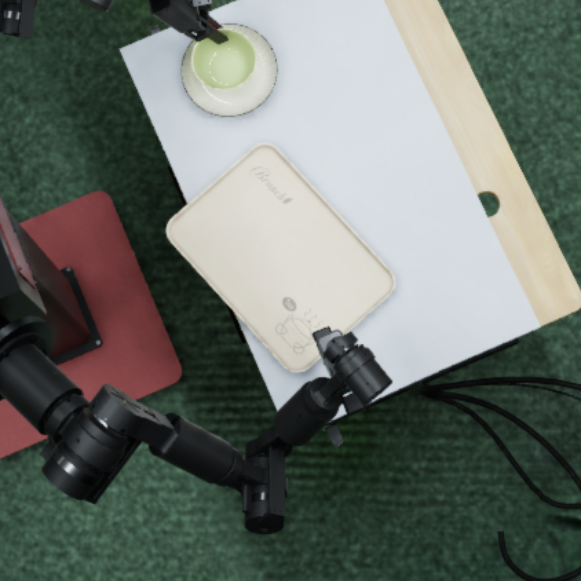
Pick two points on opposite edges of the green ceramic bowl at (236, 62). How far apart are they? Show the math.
Real size ≈ 12.1 cm
Edges: (197, 78), (252, 44)
Apparent size = √((252 − 197)² + (78 − 44)²) = 65 px
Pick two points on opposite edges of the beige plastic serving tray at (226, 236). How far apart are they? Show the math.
Real size ≈ 26.7 cm
Edges: (227, 305), (333, 209)
Apparent size = √((333 − 227)² + (305 − 209)²) = 143 px
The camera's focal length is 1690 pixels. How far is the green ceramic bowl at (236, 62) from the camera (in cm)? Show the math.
Distance from the camera = focal length × real size / apparent size = 1690 × 12.1 / 65 = 314.6 cm
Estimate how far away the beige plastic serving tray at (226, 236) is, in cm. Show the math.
Distance from the camera = focal length × real size / apparent size = 1690 × 26.7 / 143 = 315.5 cm
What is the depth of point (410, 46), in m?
3.247
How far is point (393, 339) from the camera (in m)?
3.096
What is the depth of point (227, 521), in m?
3.639
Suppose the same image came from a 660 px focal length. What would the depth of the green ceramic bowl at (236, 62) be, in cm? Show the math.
Distance from the camera = focal length × real size / apparent size = 660 × 12.1 / 65 = 122.9 cm
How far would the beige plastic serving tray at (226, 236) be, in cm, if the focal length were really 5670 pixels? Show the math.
Distance from the camera = focal length × real size / apparent size = 5670 × 26.7 / 143 = 1058.7 cm
